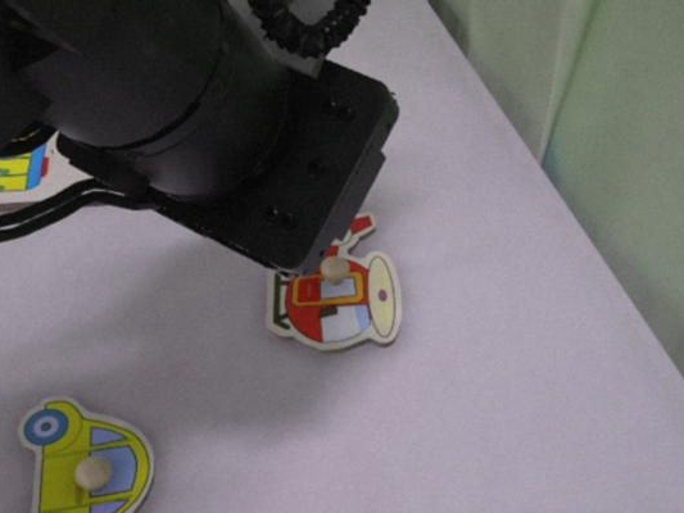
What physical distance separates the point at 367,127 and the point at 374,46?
274 millimetres

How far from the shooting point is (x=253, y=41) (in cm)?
26.4

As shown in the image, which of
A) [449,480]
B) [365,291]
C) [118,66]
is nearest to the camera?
[118,66]

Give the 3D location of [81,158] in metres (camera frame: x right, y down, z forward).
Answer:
(-0.072, -0.027, 0.260)

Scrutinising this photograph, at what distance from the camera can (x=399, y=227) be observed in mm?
443

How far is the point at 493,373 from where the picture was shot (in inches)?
15.18

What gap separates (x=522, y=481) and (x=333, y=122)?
158mm

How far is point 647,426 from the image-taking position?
37.0 centimetres

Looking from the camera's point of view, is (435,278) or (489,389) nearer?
(489,389)

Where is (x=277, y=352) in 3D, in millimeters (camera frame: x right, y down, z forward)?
(-27, 40, 390)

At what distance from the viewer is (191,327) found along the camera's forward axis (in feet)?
1.303

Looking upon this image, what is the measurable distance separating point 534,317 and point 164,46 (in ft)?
0.784

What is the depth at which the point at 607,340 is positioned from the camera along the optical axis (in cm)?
40.0

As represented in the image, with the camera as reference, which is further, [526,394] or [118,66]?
[526,394]

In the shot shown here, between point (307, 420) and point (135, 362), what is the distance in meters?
0.076

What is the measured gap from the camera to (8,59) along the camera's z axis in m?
0.197

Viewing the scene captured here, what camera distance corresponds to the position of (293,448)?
35.8cm

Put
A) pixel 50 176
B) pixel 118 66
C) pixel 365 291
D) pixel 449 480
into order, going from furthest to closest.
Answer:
pixel 50 176
pixel 365 291
pixel 449 480
pixel 118 66

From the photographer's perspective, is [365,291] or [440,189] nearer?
[365,291]

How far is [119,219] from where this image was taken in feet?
1.444

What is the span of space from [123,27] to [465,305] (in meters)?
0.241

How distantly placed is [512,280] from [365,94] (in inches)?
6.43

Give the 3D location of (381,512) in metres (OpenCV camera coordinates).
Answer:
(0.015, 0.093, 0.341)
